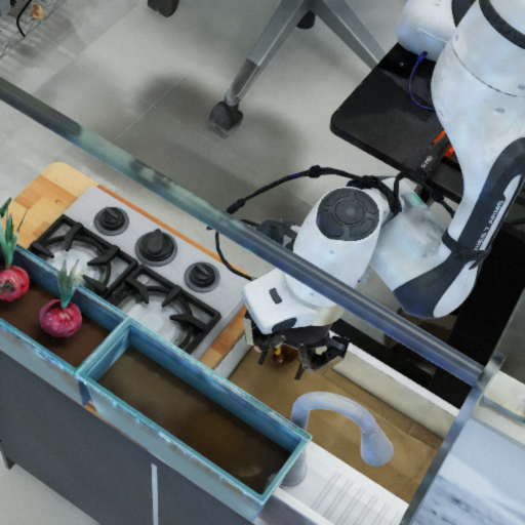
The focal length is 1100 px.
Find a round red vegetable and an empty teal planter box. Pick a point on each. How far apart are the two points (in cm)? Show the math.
Round red vegetable: pixel (52, 322), depth ≈ 130.5 cm
Empty teal planter box: pixel (153, 387), depth ≈ 130.9 cm
Offset in the image plane ≈ 14.1 cm
Depth offset = 130.9 − 130.5 = 0.4 cm
Distance = √(offset in the image plane² + depth offset²) = √(14.1² + 0.4²) = 14.1 cm
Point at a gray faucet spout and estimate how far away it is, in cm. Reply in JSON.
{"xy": [378, 446], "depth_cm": 125.2}
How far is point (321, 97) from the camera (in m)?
2.526
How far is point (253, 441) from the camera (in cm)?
128.1
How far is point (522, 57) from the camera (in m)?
1.071
